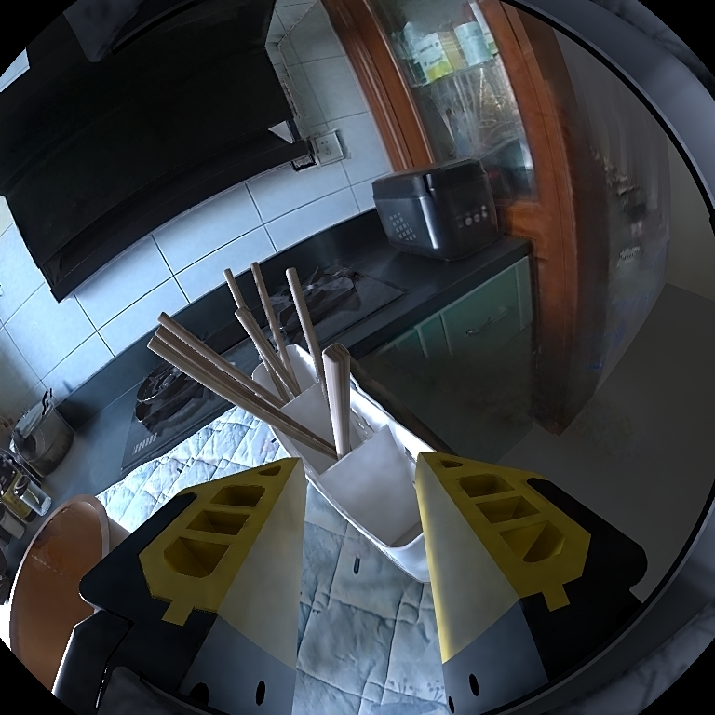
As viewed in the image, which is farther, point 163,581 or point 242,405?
point 242,405

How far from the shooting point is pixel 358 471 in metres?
0.18

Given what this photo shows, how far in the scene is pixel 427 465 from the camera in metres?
0.08

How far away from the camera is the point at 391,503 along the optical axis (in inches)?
8.22

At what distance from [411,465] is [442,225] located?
61.4 centimetres

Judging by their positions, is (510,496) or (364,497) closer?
(510,496)

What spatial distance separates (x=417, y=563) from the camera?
167mm

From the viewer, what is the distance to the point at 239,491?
0.07m

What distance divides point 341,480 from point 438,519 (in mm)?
112

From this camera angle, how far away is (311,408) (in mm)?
238

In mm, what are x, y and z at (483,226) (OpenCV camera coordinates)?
(310, -321, 680)

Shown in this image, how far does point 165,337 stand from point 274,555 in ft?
0.54

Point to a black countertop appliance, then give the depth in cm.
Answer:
(427, 216), 66.7 cm

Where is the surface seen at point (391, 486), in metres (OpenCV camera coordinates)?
(0.023, 0.088, 0.201)

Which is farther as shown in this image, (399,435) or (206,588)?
(399,435)

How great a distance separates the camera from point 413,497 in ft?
0.73

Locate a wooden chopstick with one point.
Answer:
[335, 360]

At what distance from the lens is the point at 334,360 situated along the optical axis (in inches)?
3.65

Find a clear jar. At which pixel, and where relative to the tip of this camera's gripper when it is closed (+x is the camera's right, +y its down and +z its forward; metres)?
[39, 501], offset (-0.867, 0.358, 0.374)

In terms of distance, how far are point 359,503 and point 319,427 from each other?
7.8cm
